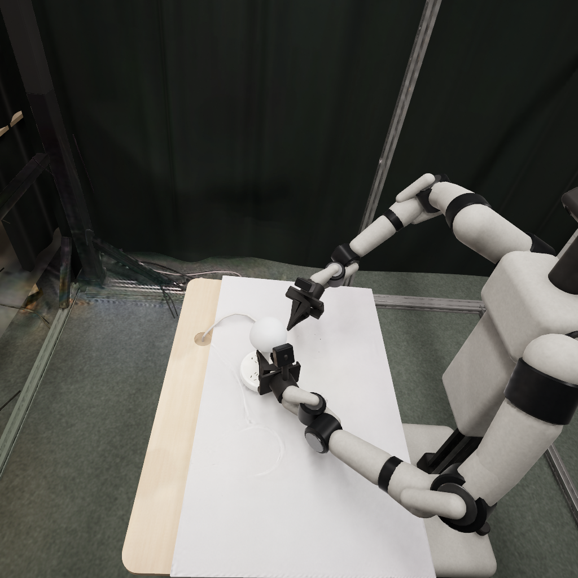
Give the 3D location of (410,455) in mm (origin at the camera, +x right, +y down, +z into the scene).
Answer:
(419, 576, 1406)

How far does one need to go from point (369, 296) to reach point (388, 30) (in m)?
1.039

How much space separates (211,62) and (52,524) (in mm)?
1760

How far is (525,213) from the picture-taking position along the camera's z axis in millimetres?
2228

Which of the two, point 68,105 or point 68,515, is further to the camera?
point 68,105

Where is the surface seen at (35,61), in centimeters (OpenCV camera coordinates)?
(-83.2, -74.7, 133.1)

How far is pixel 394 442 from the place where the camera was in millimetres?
966

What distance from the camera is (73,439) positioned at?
1.494 metres

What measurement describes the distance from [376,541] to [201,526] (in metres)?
0.346

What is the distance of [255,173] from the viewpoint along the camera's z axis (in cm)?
201.8

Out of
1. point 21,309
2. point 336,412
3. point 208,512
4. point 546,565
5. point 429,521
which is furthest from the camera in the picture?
point 21,309

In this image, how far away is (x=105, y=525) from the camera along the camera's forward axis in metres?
1.313

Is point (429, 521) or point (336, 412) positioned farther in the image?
point (429, 521)

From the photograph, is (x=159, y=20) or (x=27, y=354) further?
(x=27, y=354)

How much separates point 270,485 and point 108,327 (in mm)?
1317

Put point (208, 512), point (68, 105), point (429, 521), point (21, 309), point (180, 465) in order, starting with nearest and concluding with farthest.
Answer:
point (208, 512) → point (180, 465) → point (429, 521) → point (68, 105) → point (21, 309)

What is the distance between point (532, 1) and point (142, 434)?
86.57 inches

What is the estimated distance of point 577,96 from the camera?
5.966 feet

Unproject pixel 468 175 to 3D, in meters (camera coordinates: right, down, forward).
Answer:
(0.889, -0.565, 2.016)

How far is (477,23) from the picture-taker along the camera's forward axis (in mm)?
1554

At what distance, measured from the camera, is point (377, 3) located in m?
1.514

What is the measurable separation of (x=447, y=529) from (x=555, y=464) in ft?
2.311

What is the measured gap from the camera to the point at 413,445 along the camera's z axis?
1.433 metres
